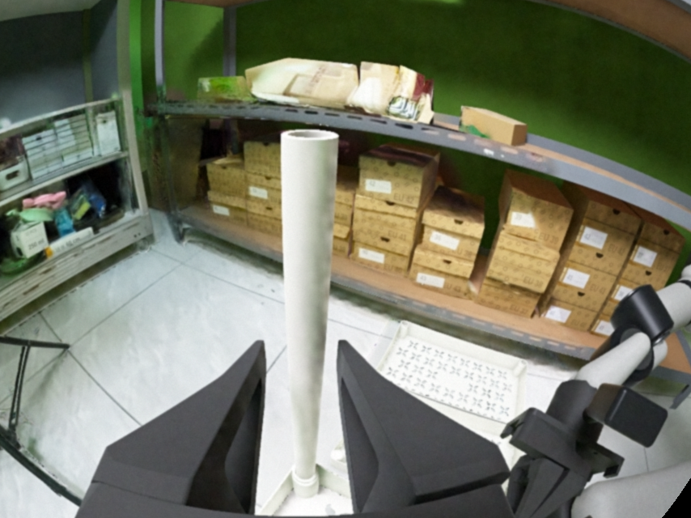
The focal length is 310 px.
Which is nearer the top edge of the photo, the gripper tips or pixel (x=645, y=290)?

pixel (x=645, y=290)

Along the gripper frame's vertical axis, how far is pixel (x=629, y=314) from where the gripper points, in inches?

2.0 in down

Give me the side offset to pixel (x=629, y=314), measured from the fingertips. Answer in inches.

12.3 in to the right

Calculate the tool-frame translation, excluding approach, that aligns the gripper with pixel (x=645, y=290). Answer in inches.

13.0 in to the right, 1.1 in down

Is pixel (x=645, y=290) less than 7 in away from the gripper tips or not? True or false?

false

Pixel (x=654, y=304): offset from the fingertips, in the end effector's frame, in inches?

13.1 in to the right, 1.4 in down, 0.9 in forward

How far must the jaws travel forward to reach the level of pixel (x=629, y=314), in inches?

1.5 in

